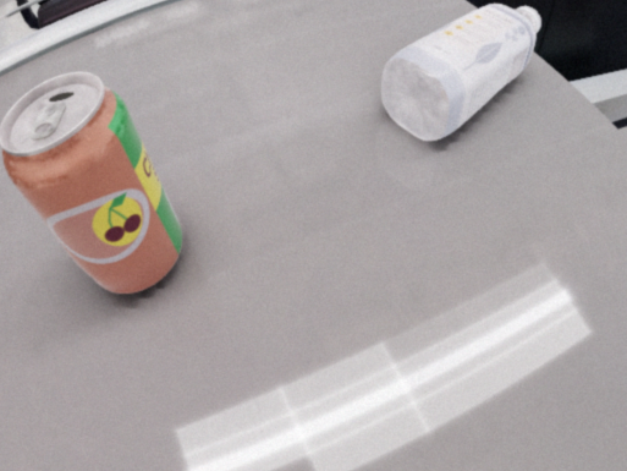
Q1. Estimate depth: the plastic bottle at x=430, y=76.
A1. roughly 27.2 centimetres

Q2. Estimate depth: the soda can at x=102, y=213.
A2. roughly 19.1 centimetres

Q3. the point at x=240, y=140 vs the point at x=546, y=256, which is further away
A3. the point at x=240, y=140

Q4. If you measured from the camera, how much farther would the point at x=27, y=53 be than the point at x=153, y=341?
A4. roughly 19.1 centimetres

